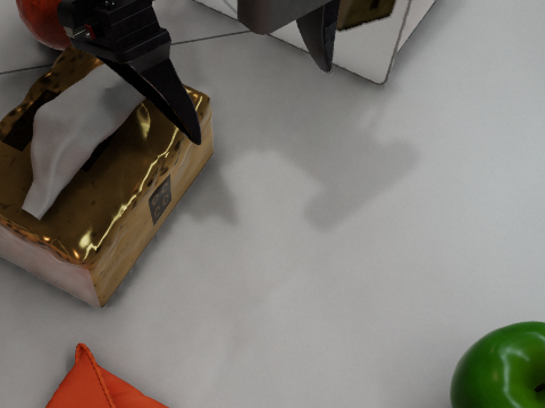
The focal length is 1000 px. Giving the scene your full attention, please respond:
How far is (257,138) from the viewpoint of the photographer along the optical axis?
0.655 metres

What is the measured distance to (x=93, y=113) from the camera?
0.542 meters

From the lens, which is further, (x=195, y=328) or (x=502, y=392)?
(x=195, y=328)

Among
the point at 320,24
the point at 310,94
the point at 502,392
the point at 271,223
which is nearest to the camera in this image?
the point at 502,392

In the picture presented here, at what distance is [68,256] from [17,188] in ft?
0.179

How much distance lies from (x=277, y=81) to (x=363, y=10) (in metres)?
0.076

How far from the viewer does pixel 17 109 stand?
0.588 m

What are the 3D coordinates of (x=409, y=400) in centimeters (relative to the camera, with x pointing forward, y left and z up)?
(56.4, -7.7, -11.1)

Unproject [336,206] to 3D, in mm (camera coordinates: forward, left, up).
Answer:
(629, -40, -2)

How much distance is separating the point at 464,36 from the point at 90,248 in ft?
1.040

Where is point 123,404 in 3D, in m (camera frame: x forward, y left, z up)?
(0.550, 0.082, -0.110)

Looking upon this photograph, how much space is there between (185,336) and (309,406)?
8.3cm

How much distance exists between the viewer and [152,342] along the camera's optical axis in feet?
1.906

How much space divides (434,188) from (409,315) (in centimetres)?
9.1

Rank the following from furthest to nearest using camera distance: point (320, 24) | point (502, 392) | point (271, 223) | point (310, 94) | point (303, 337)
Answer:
1. point (310, 94)
2. point (271, 223)
3. point (303, 337)
4. point (320, 24)
5. point (502, 392)

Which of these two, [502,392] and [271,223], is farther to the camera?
[271,223]

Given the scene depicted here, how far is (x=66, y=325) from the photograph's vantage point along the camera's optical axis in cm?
58.6

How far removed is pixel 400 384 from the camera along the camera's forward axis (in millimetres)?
569

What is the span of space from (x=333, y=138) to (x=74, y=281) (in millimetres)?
196

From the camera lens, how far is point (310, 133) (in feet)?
2.159

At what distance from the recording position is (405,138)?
65.6cm

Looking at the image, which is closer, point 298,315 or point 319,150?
point 298,315

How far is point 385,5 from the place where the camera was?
64.1 cm
